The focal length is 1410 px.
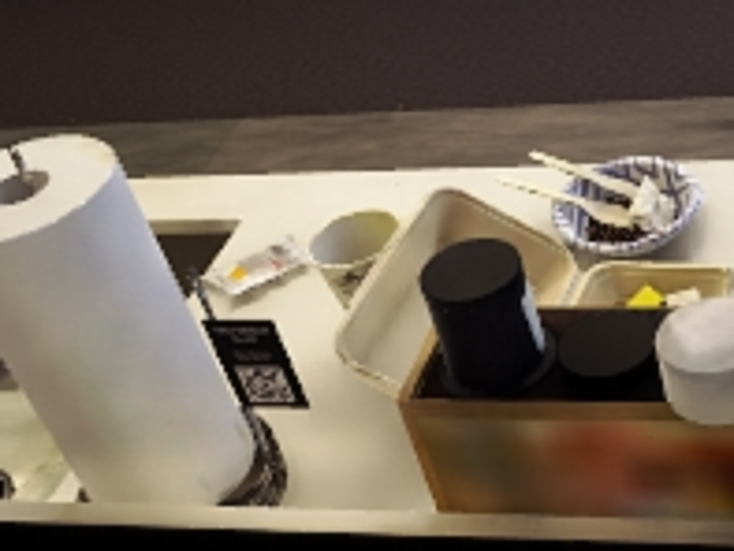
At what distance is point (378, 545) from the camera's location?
102.3 centimetres

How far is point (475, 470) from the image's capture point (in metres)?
0.991

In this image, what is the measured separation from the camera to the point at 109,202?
1.060 meters

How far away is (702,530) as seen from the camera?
92.3 centimetres

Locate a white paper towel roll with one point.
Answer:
(80, 236)

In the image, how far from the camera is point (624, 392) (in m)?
0.919

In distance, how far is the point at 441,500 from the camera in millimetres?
1023

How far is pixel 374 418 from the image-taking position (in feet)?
4.200
